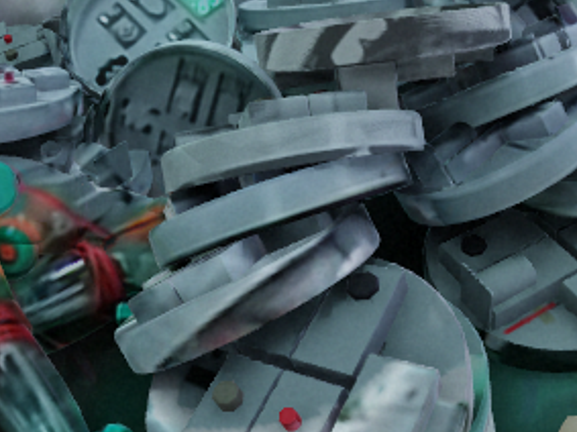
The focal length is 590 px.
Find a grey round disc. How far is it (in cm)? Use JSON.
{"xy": [321, 121], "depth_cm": 19.5}
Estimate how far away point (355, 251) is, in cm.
20.3
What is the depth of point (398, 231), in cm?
30.8
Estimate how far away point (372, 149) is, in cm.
20.3
